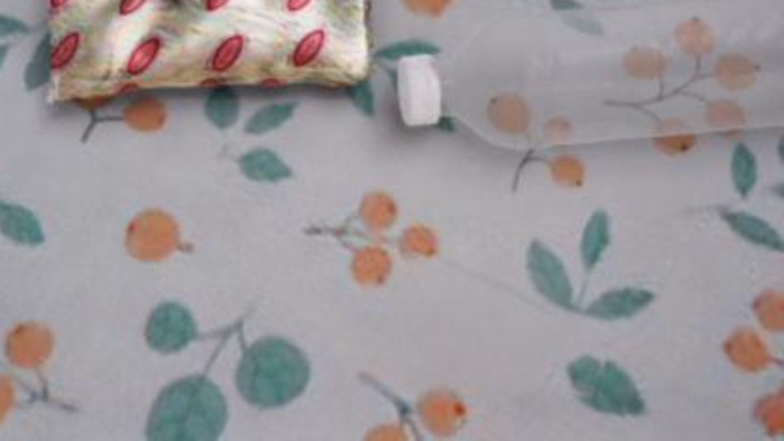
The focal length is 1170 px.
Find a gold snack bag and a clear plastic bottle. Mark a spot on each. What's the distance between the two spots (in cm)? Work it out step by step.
Gold snack bag: at (205, 25), depth ≈ 53.5 cm
Clear plastic bottle: at (651, 62), depth ≈ 51.2 cm
Difference across the image ≈ 19.7 cm
Depth difference = 53.5 - 51.2 = 2.3 cm
Total distance = sqrt(difference across the image^2 + depth difference^2) = sqrt(19.7^2 + 2.3^2) = 19.8 cm
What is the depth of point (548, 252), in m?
0.525
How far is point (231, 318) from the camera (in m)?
0.502
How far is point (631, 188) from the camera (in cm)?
54.3
